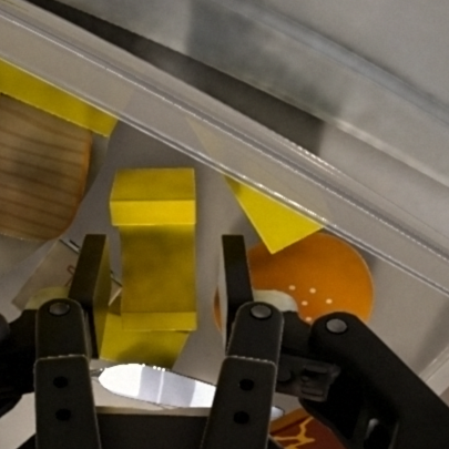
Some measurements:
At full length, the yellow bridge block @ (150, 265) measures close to 6.4 cm.
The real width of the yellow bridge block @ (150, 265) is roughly 3.0 cm.
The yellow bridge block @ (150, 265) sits 22.4 cm from the camera.
